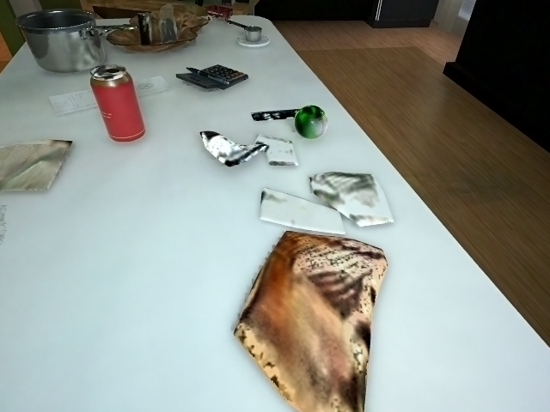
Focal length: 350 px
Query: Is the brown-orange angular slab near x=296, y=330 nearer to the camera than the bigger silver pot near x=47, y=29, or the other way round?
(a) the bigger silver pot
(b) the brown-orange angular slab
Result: (b) the brown-orange angular slab
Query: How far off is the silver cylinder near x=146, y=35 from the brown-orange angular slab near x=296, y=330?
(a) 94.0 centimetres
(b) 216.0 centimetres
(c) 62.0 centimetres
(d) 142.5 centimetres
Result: (a) 94.0 centimetres
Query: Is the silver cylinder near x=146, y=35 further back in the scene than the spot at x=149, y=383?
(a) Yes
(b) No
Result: (a) Yes
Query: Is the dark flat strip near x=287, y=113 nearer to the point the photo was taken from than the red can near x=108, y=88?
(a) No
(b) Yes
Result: (a) No
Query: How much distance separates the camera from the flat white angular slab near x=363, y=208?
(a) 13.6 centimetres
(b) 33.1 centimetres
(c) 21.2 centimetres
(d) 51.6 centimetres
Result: (d) 51.6 centimetres
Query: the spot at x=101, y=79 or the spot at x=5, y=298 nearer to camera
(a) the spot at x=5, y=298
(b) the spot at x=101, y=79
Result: (a) the spot at x=5, y=298
